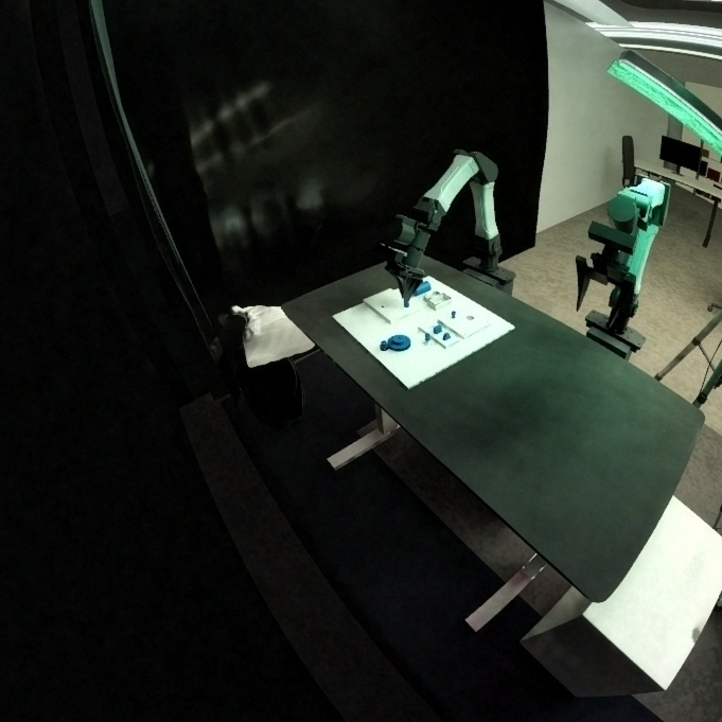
Which object lies further away from the lens, the white task board @ (428, 312) or the studio light @ (624, 71)?

the white task board

Give an estimate of the distance between pixel (50, 545) and the studio light @ (624, 71).

46in

20in — is pixel (299, 687) closer than that to the camera? (yes/no)

no

What's the range from the camera to pixel (183, 459)?

53in

